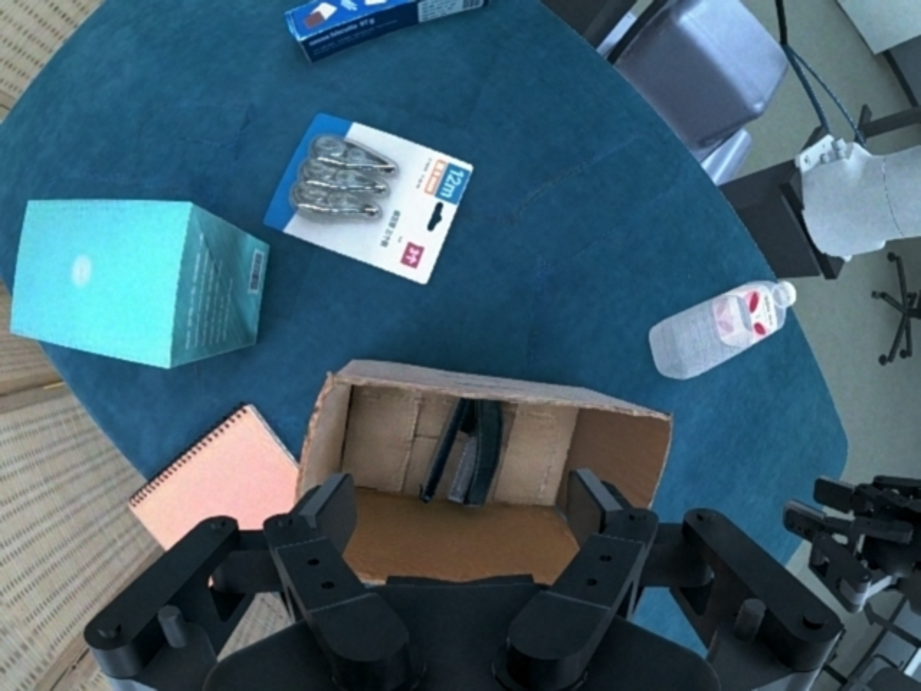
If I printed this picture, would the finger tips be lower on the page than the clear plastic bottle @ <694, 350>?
Yes.
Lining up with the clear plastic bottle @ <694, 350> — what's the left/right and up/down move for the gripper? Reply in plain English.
Move 221 mm right and 35 mm up.
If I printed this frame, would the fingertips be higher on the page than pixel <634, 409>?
No.
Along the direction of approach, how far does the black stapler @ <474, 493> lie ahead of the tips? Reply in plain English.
204 mm forward.
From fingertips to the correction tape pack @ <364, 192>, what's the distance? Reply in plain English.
Approximately 281 mm.
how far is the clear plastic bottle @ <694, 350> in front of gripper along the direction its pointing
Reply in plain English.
212 mm ahead.
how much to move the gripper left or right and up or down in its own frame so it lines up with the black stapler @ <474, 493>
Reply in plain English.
Shift 11 mm right and 91 mm down.
